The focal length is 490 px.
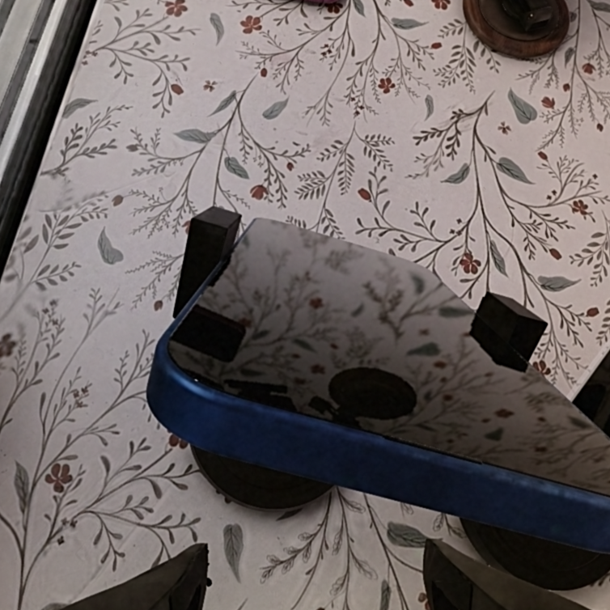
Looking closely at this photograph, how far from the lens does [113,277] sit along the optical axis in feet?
1.12

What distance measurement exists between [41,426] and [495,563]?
0.29 metres

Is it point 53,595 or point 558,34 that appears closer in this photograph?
point 53,595

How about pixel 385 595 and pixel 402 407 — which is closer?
pixel 402 407

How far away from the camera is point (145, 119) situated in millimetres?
376

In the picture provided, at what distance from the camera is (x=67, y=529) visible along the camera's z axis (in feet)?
0.97

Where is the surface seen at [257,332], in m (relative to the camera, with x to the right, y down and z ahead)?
(-0.007, 0.004, 0.075)

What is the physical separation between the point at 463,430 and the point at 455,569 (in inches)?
3.49

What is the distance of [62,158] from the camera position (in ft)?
1.18

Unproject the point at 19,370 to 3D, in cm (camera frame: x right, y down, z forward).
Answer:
(-18.5, 4.2, 31.9)

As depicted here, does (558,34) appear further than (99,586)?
Yes

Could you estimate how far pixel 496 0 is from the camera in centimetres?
42.7

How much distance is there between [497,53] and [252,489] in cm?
40.2

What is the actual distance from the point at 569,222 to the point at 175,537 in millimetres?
361

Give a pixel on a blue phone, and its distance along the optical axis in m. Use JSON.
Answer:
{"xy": [373, 387], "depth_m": 0.069}

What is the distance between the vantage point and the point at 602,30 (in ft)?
1.44

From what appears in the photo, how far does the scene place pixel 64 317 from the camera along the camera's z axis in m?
0.33

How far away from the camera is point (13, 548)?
29.1 cm
